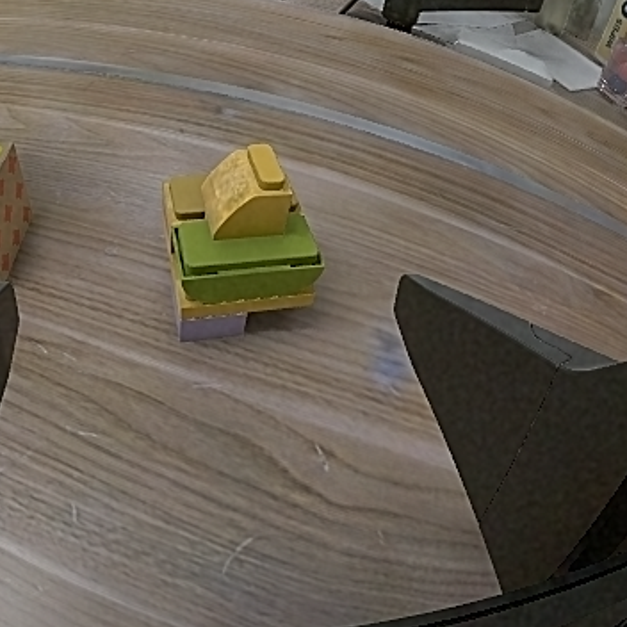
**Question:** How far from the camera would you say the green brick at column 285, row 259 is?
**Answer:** 0.218 meters

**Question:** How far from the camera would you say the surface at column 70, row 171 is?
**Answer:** 0.299 meters

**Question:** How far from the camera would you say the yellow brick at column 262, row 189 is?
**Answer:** 0.204 meters

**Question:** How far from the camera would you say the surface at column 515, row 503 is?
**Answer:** 0.082 meters

